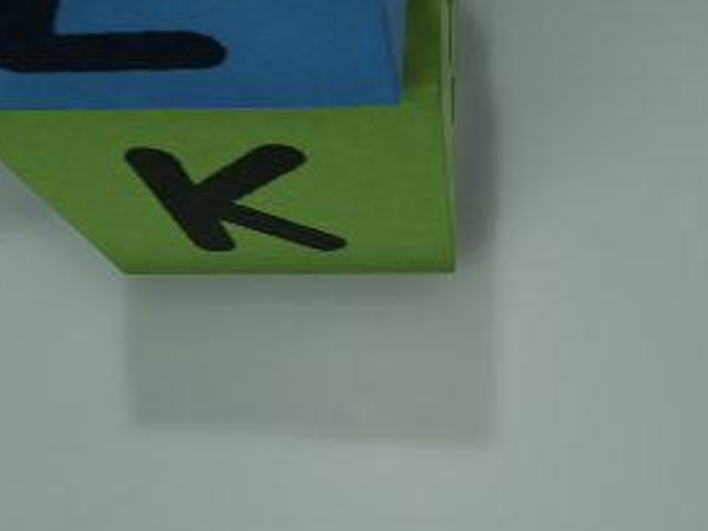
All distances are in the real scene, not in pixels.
- How distant is the spot at pixel (170,445) from the spot at pixel (473,414)?
- Roughly 43 mm
- what is distance of the spot at pixel (396,211) to the camera
- Roughly 111 mm
- how far away is the spot at pixel (637,288) from the camera in this shot
- Roughly 127 mm
